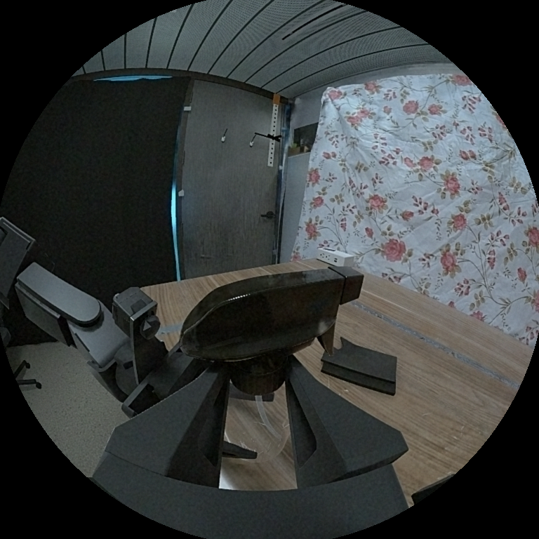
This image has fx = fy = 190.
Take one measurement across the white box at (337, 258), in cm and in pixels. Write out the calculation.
Actual size ≈ 15.2 cm
Opposite edges: (317, 252), (353, 264)
Apparent size = √((353 − 317)² + (264 − 252)²) = 38 px
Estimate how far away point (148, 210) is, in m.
1.257
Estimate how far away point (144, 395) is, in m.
0.106
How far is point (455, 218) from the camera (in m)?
0.365
